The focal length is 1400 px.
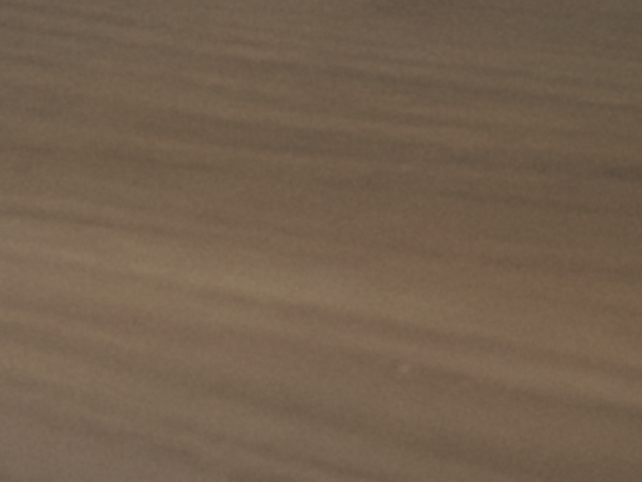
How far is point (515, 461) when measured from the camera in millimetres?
246

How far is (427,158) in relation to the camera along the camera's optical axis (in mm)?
298

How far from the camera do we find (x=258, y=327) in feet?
0.886

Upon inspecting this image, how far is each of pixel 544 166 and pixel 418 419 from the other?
6.9 centimetres

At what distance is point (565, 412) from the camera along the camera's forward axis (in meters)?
0.252

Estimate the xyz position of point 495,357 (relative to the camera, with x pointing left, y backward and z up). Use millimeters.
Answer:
(-33, -261, -22)

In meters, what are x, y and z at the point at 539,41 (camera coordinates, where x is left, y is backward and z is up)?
(-0.050, -0.321, 0.045)

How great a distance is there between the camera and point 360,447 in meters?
0.250

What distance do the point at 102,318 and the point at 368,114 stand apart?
0.251ft

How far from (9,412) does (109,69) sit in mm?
97

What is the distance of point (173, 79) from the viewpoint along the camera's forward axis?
32.1 cm

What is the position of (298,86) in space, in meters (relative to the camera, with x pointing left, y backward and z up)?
(0.005, -0.317, 0.035)

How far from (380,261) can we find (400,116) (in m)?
0.042

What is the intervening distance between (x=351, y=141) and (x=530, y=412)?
79mm

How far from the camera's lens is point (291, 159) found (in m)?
0.301

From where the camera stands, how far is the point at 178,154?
0.304 m

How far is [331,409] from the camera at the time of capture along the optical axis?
25.6 cm
